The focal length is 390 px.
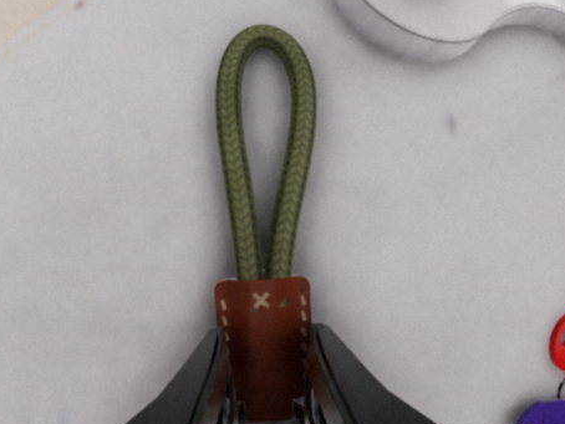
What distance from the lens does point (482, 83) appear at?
0.111 metres

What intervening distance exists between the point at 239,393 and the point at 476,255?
78 mm

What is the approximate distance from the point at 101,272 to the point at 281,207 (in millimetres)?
53

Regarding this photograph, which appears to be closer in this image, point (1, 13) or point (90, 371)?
point (90, 371)

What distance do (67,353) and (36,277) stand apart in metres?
0.024

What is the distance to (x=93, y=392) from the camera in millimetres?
96

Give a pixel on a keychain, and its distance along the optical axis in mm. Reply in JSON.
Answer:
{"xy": [269, 326], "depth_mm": 91}

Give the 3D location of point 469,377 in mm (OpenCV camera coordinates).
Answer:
(59, 51, 105)

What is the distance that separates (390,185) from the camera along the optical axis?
106mm

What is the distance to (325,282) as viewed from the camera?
10.3cm

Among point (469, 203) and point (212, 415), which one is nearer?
point (212, 415)

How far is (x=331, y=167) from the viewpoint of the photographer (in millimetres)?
105

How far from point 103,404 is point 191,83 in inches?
3.79

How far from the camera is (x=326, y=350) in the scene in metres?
0.078

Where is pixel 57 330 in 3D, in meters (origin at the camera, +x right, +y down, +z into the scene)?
(-0.065, 0.034, 0.096)

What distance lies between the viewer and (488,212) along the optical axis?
108 mm

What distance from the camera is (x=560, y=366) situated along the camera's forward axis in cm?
10.4

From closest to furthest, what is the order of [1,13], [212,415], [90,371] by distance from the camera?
[212,415] < [90,371] < [1,13]
